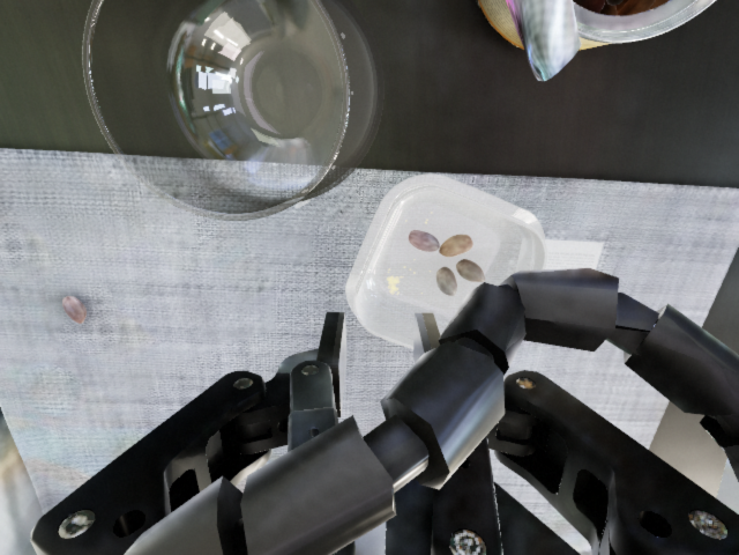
spatial distance the almond at 425,243 to pixel 83,119 - 7in
Euclidean pixel 537,10–pixel 285,371 - 5in
sensor-to-almond at 425,243 distance - 9in
pixel 83,119 camera depth - 8in
